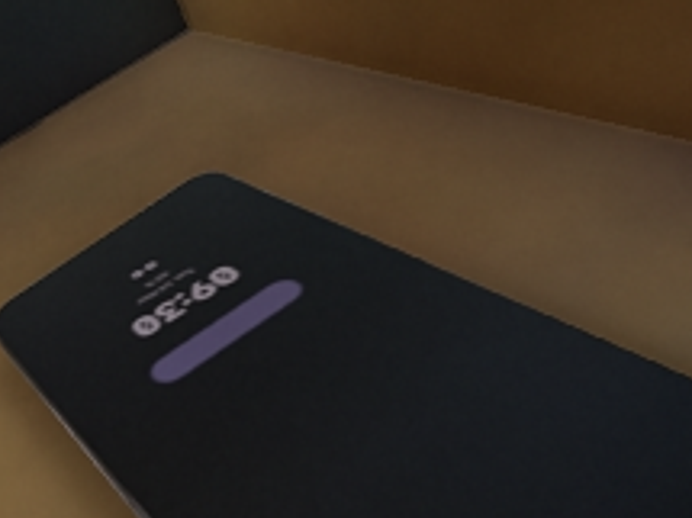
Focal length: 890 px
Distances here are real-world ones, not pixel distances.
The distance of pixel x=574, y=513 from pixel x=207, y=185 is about 0.140 metres.
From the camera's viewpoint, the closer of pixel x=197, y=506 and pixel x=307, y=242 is pixel x=197, y=506.
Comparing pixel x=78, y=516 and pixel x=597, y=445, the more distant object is pixel x=78, y=516.
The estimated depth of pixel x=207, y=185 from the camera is 0.248 metres.
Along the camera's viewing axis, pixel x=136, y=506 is 0.163 metres out.
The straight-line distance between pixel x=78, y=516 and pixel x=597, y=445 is 0.098 metres.
